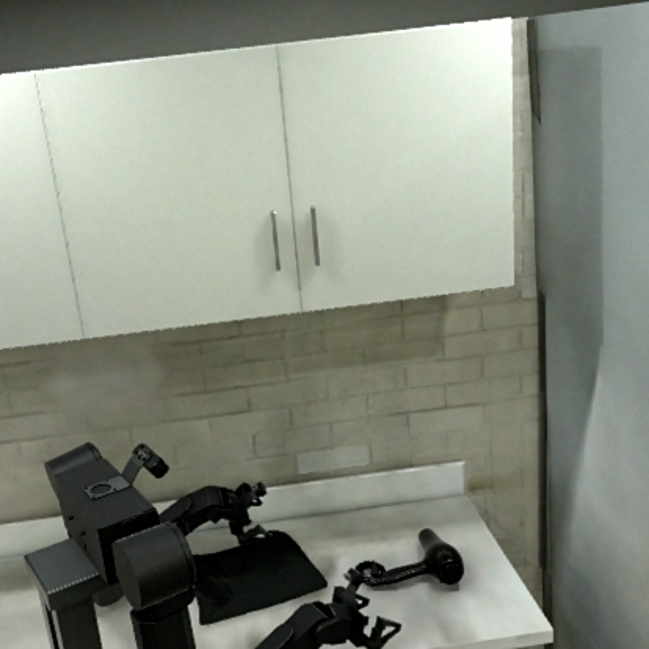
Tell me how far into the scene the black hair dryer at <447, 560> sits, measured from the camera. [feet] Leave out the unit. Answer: 6.4
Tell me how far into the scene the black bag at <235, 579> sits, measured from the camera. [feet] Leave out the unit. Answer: 6.7
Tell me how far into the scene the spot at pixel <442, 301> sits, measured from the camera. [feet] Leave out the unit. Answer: 7.3
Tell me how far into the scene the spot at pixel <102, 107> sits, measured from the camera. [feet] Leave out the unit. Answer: 5.1
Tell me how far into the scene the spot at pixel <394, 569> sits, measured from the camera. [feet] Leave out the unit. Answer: 6.6
